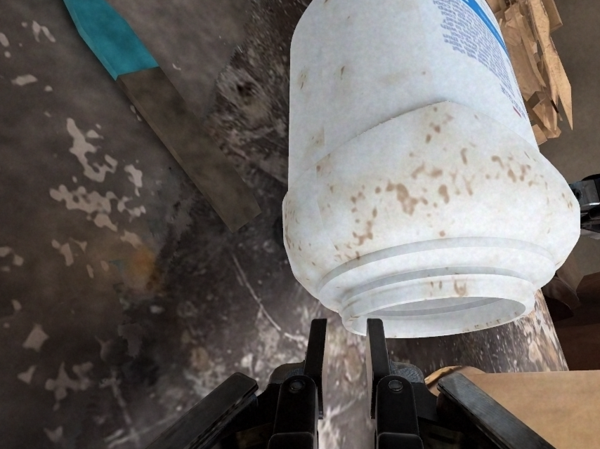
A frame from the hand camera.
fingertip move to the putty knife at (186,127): 7 centimetres left, 9 centimetres up, 4 centimetres forward
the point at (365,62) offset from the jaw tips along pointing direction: 3 centimetres
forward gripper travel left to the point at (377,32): 3 centimetres
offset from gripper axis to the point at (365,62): 1 centimetre right, 11 centimetres up
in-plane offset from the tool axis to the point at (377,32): 1 centimetre right, 12 centimetres up
